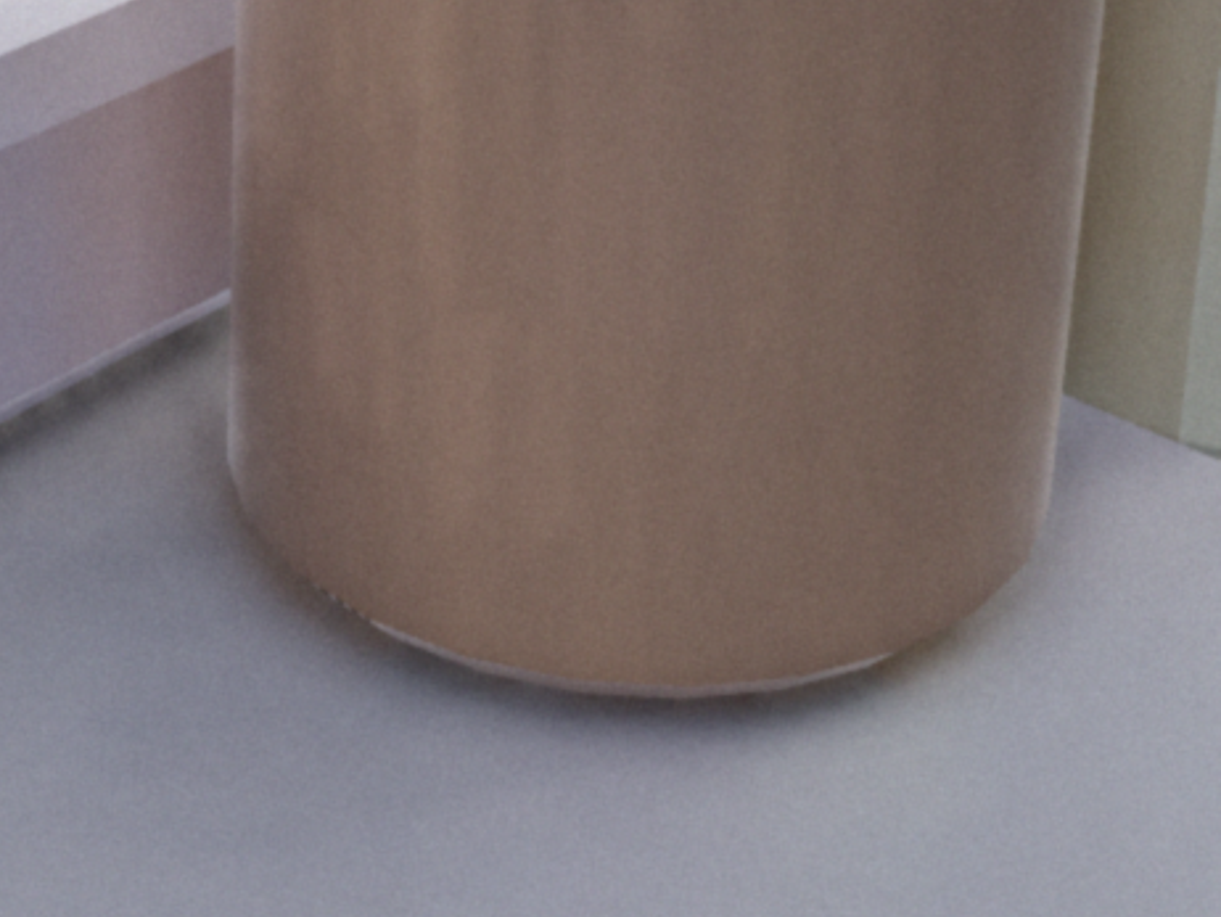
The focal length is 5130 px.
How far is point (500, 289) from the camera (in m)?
0.449
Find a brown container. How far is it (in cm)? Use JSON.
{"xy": [577, 284], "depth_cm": 44.6}
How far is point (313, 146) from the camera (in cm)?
45.7
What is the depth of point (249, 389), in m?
0.481
